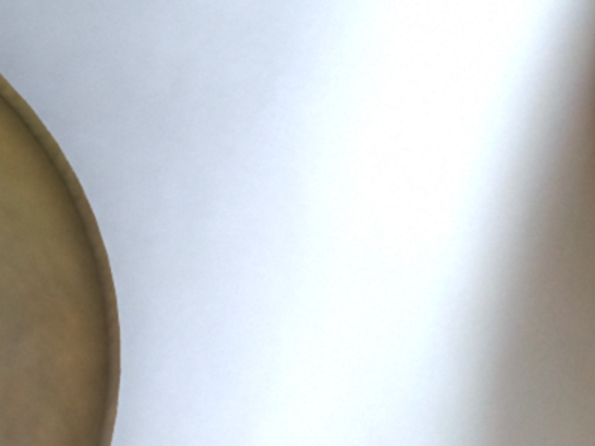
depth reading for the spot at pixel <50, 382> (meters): 0.24
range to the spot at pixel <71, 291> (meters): 0.23
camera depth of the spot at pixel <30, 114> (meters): 0.20
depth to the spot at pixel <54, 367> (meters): 0.24
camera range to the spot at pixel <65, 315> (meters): 0.23
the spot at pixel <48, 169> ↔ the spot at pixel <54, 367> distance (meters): 0.04
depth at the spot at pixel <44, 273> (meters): 0.23
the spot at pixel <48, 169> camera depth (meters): 0.21
